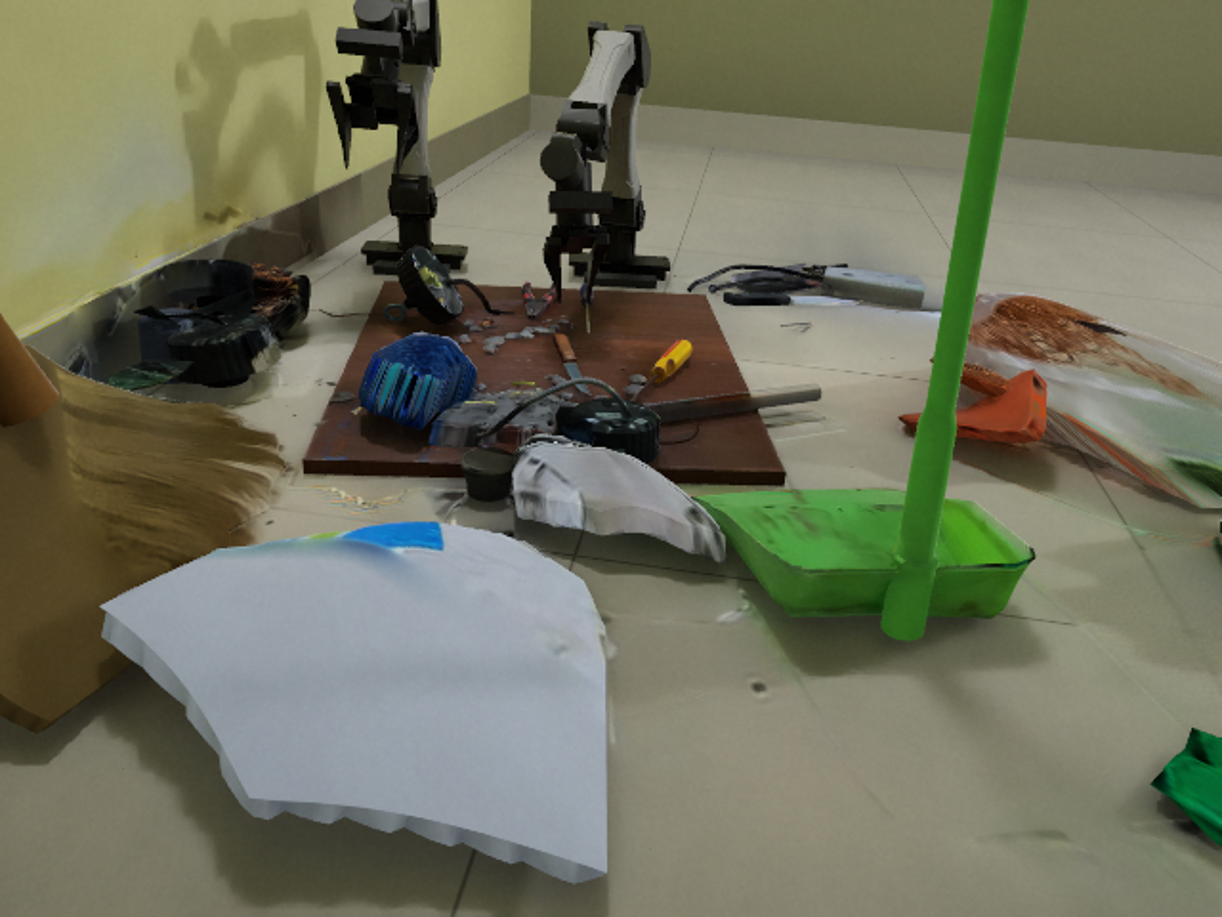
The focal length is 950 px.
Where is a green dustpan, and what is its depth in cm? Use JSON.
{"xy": [951, 562], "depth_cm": 102.5}
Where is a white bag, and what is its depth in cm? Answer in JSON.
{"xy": [380, 709], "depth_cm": 70.0}
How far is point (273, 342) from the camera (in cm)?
131.0
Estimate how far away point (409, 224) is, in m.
1.81
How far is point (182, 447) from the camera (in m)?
1.11
